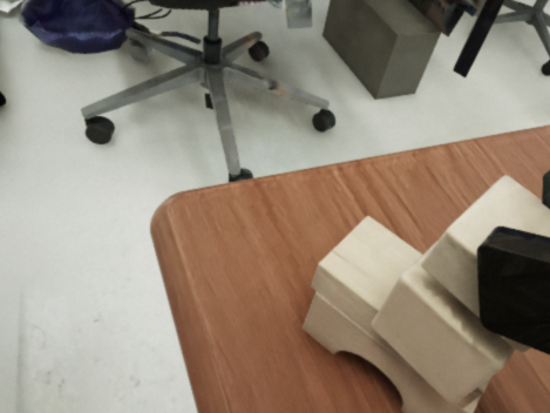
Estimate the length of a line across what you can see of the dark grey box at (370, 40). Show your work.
Actual size ≈ 30.6 cm
Opposite edges: (347, 65), (409, 2)
Apparent size = √((409 - 347)² + (65 - 2)²) = 88 px
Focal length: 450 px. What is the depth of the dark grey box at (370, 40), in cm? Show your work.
Distance = focal length × actual size / apparent size = 450 × 30.6 / 88 = 156.5 cm
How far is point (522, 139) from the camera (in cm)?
29.3
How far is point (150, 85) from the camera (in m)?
1.177
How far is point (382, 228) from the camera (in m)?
0.157
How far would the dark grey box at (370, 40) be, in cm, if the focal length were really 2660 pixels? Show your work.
Distance = focal length × actual size / apparent size = 2660 × 30.6 / 88 = 925.0 cm
